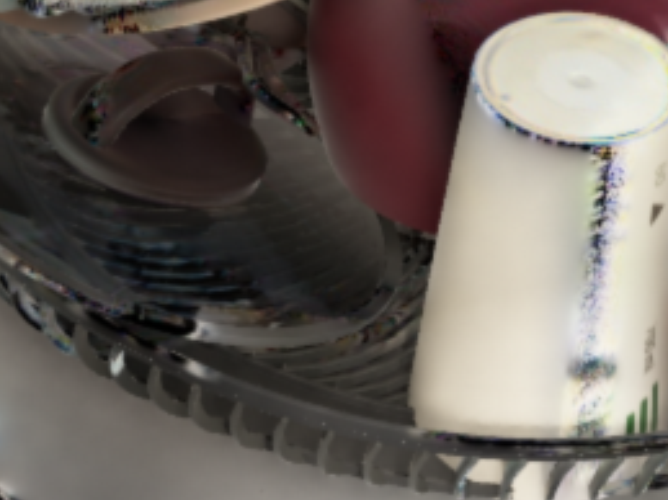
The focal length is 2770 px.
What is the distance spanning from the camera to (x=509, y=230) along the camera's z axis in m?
0.844

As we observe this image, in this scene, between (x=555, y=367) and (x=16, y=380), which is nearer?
(x=555, y=367)

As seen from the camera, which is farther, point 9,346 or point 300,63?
point 300,63

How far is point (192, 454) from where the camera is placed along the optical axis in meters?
0.937

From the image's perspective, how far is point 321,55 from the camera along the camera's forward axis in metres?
0.965

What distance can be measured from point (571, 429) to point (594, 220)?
8.4cm

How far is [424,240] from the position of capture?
995mm

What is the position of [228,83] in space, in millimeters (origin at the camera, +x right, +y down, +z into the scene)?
(-36, -56, 939)

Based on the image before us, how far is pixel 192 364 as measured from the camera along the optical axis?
86.1 centimetres

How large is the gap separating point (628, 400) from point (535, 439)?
0.173 ft

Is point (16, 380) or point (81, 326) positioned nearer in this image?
point (81, 326)

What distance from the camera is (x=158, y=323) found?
87.4 cm

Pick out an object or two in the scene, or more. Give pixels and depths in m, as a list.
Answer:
- white cylindrical container (537, 356): 0.869 m

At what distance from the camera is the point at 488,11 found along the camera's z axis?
91.4cm

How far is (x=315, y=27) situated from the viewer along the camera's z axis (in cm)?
97.0

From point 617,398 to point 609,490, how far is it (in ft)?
0.128

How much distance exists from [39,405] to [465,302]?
0.539 feet

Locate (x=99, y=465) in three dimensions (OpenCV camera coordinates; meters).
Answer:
(-0.079, 0.073, 0.932)
